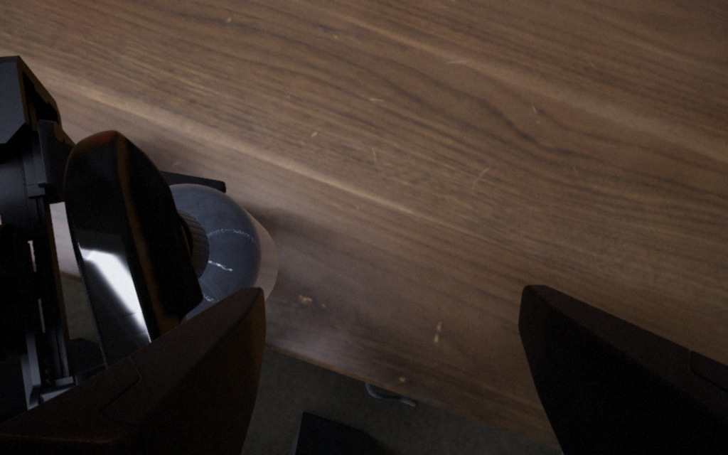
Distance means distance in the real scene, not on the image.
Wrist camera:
<question>Could you work out the distance between point [326, 298] and point [311, 373]? Use a full sentence.</question>
<answer>In the real scene, point [326, 298] and point [311, 373] are separated by 89.1cm, point to point.</answer>
<question>Hey, which is nearer the camera, point [326, 298] or point [457, 454]? Use a full sentence.</question>
<answer>Of point [326, 298] and point [457, 454], the camera is closer to point [326, 298].</answer>
<question>How much distance separates the camera from point [153, 193]? Use a full sentence.</question>
<answer>Point [153, 193] appears at a camera distance of 16.5cm.</answer>
<question>Distance, point [438, 264] to point [207, 450]? Use a full sentence.</question>
<answer>Point [438, 264] and point [207, 450] are 28.0cm apart.</answer>
<question>Okay, point [1, 154] versus point [207, 450]: which one's closer to the camera? Use a full sentence.</question>
<answer>Point [1, 154] and point [207, 450] differ in depth, and the closer of them is point [207, 450].</answer>
<question>At what distance from the camera does point [311, 373] appear? Use a full sentence.</question>
<answer>The distance from the camera to point [311, 373] is 118.2cm.</answer>
<question>distance camera point [438, 264]
Use a full sentence.</question>
<answer>The range from the camera to point [438, 264] is 34.6cm.</answer>
